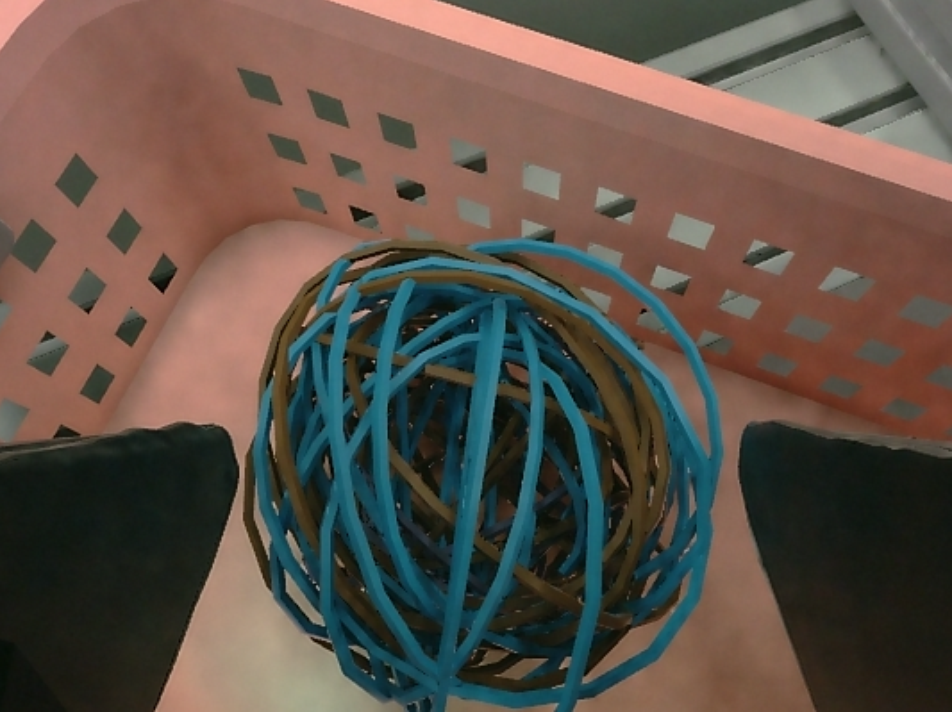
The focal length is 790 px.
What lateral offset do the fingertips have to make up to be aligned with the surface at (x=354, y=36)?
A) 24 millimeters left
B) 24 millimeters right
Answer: A
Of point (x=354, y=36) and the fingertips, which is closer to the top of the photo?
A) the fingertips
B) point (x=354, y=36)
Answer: B
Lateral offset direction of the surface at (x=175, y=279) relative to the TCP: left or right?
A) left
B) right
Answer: A
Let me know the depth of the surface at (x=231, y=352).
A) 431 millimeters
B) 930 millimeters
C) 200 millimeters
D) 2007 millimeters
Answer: C
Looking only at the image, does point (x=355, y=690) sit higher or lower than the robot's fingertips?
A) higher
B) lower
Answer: B
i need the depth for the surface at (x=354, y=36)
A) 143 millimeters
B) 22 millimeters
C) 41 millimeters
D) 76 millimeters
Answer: A
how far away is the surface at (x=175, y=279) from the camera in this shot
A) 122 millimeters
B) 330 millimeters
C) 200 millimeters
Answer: C
